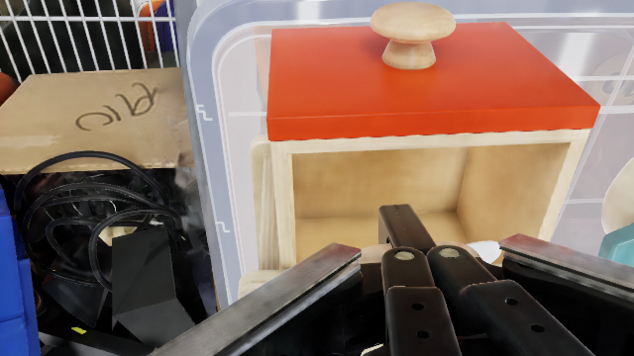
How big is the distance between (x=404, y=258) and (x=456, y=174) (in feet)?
0.563

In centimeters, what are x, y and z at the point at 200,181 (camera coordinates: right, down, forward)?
(-9.4, 0.3, 39.1)

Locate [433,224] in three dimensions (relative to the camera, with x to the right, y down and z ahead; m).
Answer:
(0.071, 0.029, 0.293)

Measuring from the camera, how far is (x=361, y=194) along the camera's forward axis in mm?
290

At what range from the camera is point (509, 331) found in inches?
3.53

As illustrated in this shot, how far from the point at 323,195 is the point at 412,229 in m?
0.143

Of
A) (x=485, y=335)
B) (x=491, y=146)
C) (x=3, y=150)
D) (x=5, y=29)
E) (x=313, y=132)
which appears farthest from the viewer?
(x=5, y=29)

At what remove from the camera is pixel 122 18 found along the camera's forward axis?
575mm

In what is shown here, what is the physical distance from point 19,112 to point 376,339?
542 millimetres

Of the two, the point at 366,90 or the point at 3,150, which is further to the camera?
the point at 3,150

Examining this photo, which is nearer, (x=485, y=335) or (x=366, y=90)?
(x=485, y=335)

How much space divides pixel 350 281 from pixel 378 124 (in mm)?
64

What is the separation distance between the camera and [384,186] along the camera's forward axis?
28.8 cm

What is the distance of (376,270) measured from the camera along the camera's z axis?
131 millimetres

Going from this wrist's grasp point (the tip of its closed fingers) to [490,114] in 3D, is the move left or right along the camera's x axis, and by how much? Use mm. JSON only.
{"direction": "right", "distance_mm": 31}

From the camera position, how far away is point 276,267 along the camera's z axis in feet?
0.684

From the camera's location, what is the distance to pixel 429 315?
95 millimetres

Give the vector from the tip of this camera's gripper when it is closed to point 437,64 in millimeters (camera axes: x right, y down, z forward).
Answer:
(20, -64, 20)

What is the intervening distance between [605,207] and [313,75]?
0.233 m

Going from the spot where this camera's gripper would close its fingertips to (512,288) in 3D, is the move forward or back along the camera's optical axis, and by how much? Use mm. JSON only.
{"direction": "back", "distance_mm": 71}

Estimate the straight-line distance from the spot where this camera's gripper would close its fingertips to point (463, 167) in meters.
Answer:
0.125

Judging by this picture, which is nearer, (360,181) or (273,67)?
(273,67)

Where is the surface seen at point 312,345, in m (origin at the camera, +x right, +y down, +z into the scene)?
(-0.001, 0.043, 0.123)

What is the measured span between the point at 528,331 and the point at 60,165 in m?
0.461

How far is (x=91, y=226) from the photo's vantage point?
534 millimetres

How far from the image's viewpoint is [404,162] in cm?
27.8

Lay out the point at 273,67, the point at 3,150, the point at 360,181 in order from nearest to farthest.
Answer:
1. the point at 273,67
2. the point at 360,181
3. the point at 3,150
